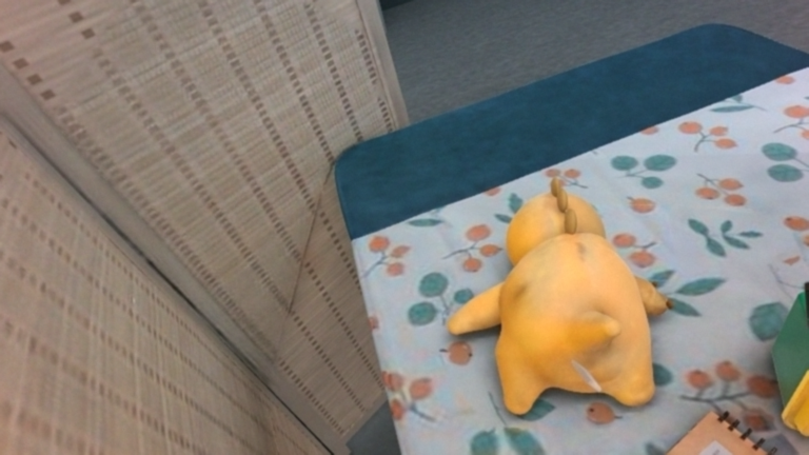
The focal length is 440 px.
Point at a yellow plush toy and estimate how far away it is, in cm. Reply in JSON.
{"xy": [593, 311], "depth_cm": 31.9}
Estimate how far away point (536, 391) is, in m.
0.359
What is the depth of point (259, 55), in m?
0.592
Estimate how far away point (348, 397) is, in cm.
101.7
